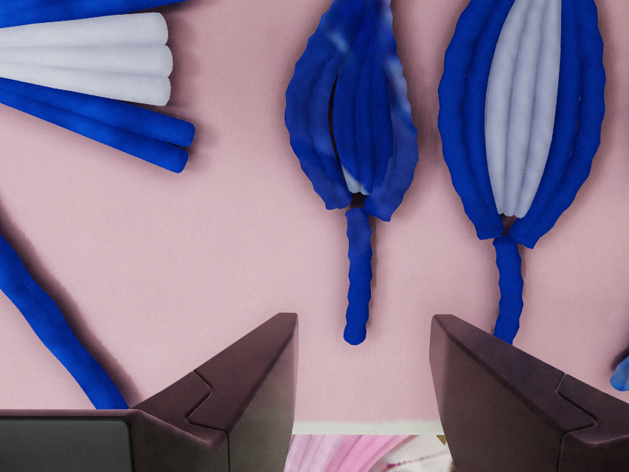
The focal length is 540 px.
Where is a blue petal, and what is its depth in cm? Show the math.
Location: (358, 14)
Edges: (300, 163), (417, 145)
Apparent size = √((417 − 300)² + (163 − 145)²) = 118 px
True size ≈ 2.7 cm
Distance from the camera = focal length × true size / apparent size = 540 × 2.7 / 118 = 12.4 cm
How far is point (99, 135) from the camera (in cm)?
12.3
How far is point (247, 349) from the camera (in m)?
0.085
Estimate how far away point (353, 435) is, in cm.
41.0
